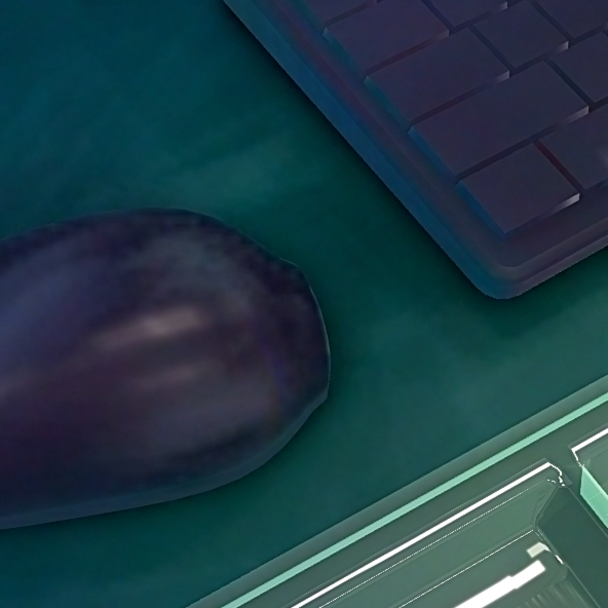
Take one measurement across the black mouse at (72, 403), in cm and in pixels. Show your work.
Real size ≈ 6.1 cm
Opposite edges: (40, 225), (93, 514)
Size in the image = √((93 − 40)² + (514 − 225)²) = 294 px
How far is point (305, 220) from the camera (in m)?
0.222
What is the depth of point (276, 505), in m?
0.187
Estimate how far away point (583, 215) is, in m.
0.205
